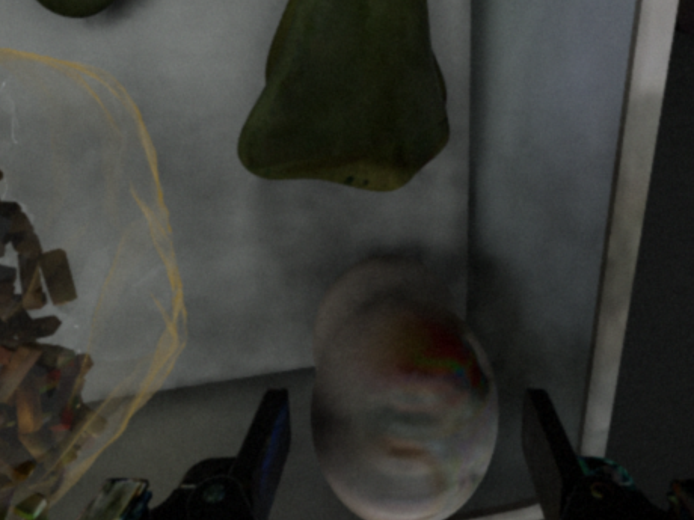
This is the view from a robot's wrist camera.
**Question:** Give the 3D distance separating the point at 432,79 and the whitish rounded toy at pixel 424,394.
**Answer:** 9 centimeters.

**Question:** How far does the point at 432,79 lie from the point of view of this shot?
**Answer:** 15 centimeters.

**Question:** Please tell me the depth of the point at 498,463 as seen from the camera.
**Answer:** 21 centimeters.

**Question:** What's the distance to the whitish rounded toy at pixel 424,394 from the camera position?
**Answer:** 15 centimeters.

**Question:** Tell me if the point at 647,327 is farther away than the point at 516,229.
**Answer:** Yes.

